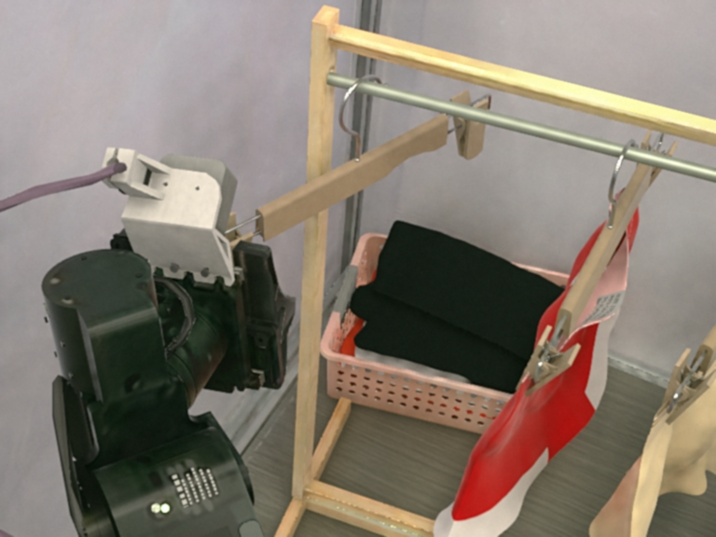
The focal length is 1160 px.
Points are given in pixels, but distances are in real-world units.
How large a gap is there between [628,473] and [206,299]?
1.272 ft

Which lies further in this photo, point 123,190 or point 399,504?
point 399,504

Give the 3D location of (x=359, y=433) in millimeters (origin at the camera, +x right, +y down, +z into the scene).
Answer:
(2, 186, 1311)

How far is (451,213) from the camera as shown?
142.8cm

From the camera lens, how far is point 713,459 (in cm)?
100.1

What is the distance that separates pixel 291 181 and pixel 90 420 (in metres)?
0.702

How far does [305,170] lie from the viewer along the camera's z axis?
1.297 metres

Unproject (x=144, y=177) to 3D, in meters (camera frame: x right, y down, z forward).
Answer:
(-0.122, -0.052, 0.660)

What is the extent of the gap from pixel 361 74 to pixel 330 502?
1.557 feet

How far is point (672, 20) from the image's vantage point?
3.704 feet

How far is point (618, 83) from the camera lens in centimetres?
120.2

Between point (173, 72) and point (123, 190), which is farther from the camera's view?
point (173, 72)

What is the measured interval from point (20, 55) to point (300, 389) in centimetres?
44.9

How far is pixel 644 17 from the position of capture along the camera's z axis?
114.1cm

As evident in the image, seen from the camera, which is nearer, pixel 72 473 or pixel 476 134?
pixel 72 473

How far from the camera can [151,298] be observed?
60.3cm

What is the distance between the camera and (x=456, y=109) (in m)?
0.824

